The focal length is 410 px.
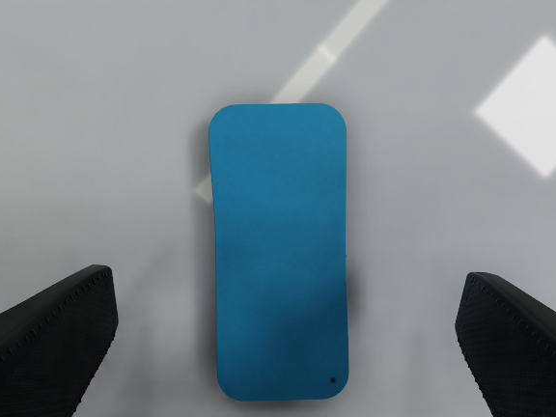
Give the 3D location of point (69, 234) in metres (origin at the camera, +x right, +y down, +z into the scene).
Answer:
(-0.083, 0.010, 0.164)

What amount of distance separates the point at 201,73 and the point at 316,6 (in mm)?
51

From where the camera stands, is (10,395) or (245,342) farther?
(245,342)

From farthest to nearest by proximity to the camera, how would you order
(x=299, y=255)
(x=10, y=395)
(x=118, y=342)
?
(x=118, y=342) → (x=299, y=255) → (x=10, y=395)

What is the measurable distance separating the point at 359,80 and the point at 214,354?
0.409 feet

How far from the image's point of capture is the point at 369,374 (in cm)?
16.7

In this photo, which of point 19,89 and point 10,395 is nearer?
point 10,395

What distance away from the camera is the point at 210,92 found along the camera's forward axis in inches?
6.25

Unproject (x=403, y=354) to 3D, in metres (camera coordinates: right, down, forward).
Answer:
(0.052, 0.060, 0.166)

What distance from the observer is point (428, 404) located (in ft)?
0.552

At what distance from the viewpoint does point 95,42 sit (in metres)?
0.158

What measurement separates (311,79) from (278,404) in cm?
13.3

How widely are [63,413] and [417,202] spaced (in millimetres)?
134

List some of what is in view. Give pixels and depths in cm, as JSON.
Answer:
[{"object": "blue rounded slab", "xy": [296, 160], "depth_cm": 14.4}]

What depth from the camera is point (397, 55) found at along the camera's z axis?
157 millimetres

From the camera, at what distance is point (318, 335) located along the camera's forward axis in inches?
5.86

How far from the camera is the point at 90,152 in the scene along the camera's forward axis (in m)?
0.161

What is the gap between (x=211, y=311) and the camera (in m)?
0.166
